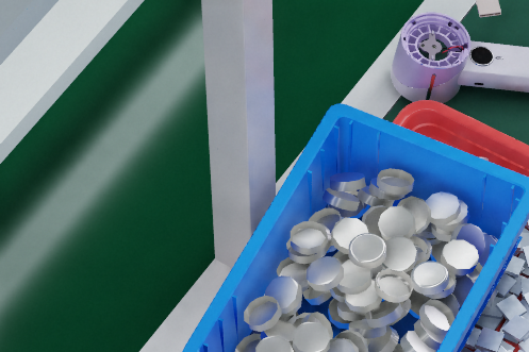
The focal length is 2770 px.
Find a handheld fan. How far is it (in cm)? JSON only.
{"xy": [443, 68], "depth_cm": 248.3}
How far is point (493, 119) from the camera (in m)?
2.529
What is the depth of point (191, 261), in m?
2.443
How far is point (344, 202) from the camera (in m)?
2.379
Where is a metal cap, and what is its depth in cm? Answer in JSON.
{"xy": [436, 281], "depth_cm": 231.4}
